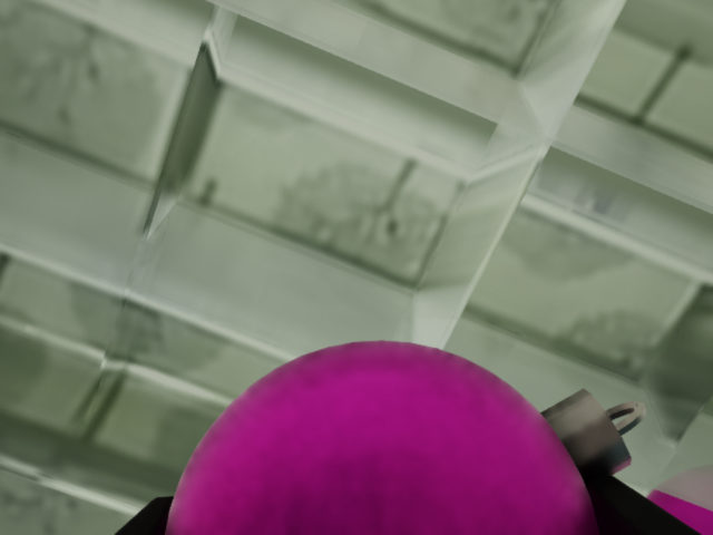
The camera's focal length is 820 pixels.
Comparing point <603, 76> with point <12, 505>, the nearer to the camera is point <603, 76>.
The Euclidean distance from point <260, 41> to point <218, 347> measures 0.09 meters.
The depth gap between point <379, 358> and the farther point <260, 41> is 0.11 meters.
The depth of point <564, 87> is 0.16 meters.
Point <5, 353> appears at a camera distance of 0.24 meters.
